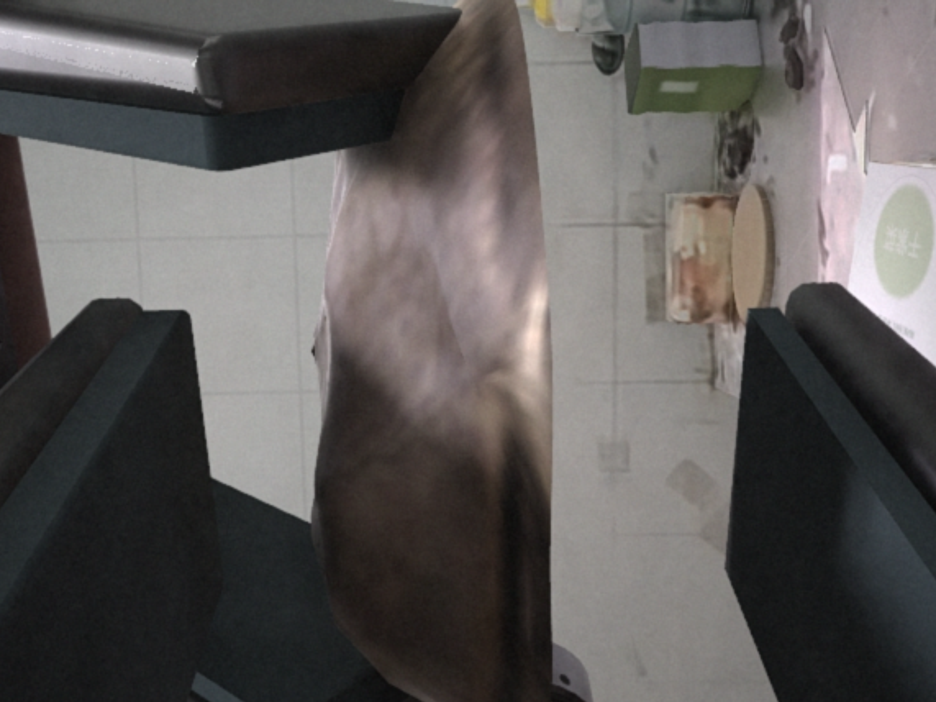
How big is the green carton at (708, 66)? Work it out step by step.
Actual size ≈ 14.9 cm
Endpoints: (624, 68), (760, 65)
Apparent size = sqrt((760 - 624)^2 + (68 - 65)^2) = 136 px
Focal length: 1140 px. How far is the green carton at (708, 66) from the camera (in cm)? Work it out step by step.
Depth = focal length * actual size / apparent size = 1140 * 14.9 / 136 = 124.9 cm
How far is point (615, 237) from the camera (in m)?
1.461
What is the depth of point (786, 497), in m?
0.067
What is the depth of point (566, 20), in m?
1.329
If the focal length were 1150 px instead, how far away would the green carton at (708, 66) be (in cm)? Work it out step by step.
Depth = focal length * actual size / apparent size = 1150 * 14.9 / 136 = 126.0 cm
